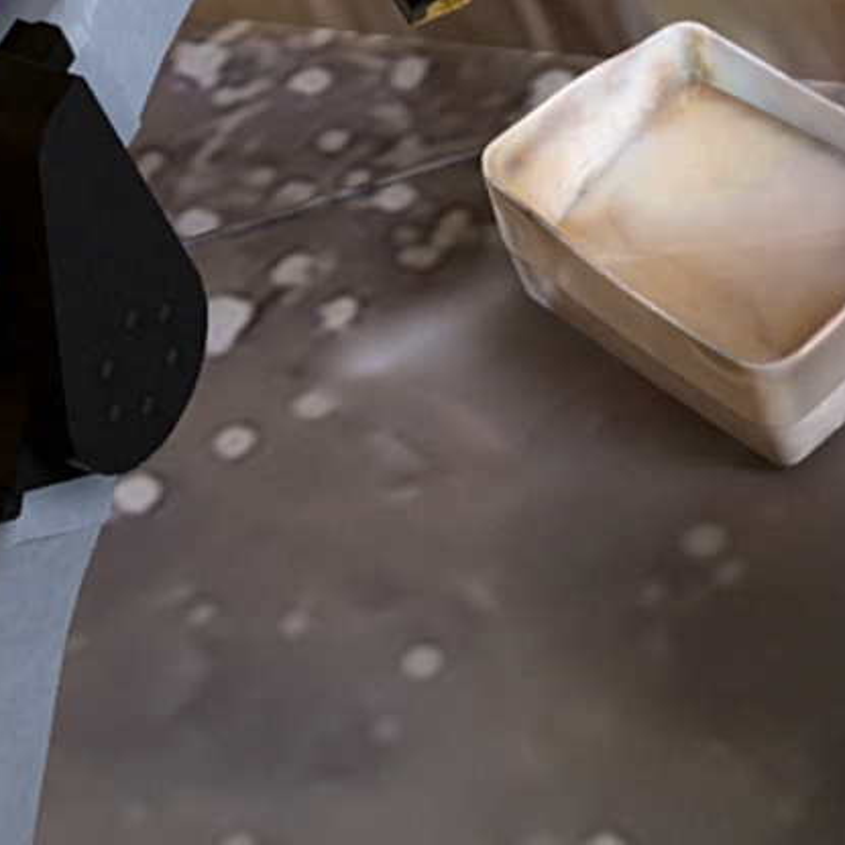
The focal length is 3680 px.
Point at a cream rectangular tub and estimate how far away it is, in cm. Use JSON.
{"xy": [827, 284], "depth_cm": 137.4}
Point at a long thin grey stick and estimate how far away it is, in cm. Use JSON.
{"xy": [357, 188], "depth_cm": 151.9}
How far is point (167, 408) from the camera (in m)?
1.002
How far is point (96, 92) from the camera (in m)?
0.958
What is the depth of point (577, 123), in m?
1.444
